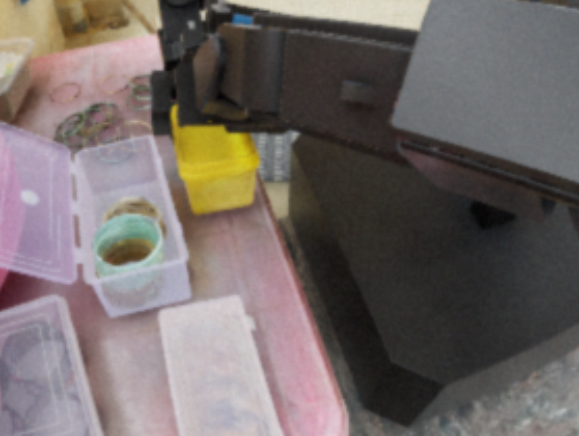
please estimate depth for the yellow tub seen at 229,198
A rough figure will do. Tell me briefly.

55 cm from the camera.

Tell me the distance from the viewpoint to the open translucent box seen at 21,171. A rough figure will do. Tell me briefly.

It's about 44 cm away.

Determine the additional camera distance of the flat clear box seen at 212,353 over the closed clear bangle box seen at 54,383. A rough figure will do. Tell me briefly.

6 cm more distance.

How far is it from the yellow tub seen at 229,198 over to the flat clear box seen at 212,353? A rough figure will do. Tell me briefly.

Roughly 20 cm in a straight line.

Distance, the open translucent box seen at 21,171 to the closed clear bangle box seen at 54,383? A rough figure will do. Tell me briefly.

Best guess: 23 cm.

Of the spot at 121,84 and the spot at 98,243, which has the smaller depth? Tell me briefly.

The spot at 98,243 is nearer.

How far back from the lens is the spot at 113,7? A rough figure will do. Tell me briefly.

I'd estimate 173 cm.

